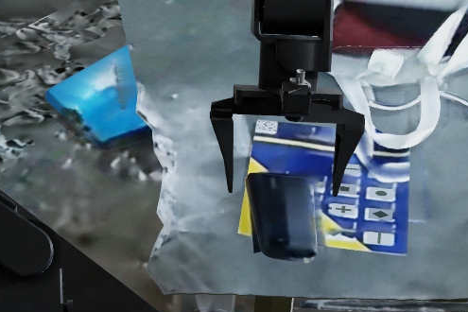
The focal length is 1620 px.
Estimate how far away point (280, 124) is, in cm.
173.7
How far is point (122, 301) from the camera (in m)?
2.003
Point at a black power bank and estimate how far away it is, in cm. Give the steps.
Location: (286, 213)
Edges: (250, 219), (314, 215)
Apparent size = sqrt((314 - 250)^2 + (219 - 215)^2) = 64 px
Physical size ≈ 6.3 cm
Distance = focal length * physical size / apparent size = 1620 * 6.3 / 64 = 159.5 cm
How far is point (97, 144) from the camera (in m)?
2.658
